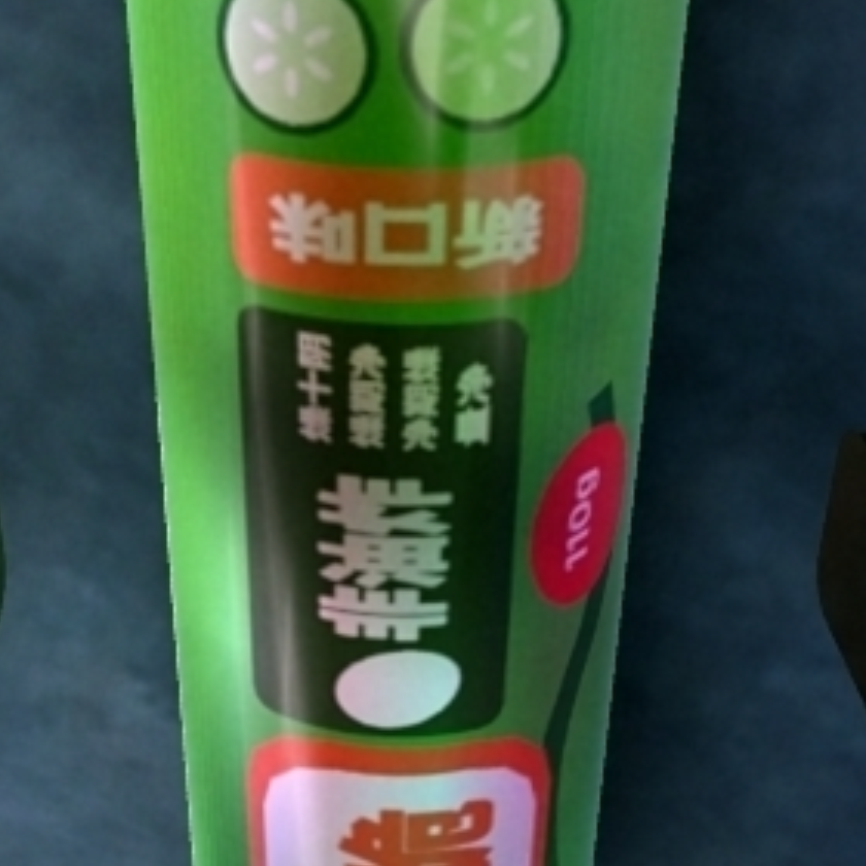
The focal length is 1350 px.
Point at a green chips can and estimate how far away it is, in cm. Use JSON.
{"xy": [323, 354], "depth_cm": 14.8}
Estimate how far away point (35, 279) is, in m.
0.23
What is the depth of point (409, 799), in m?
0.18
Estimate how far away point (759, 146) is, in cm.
19.9
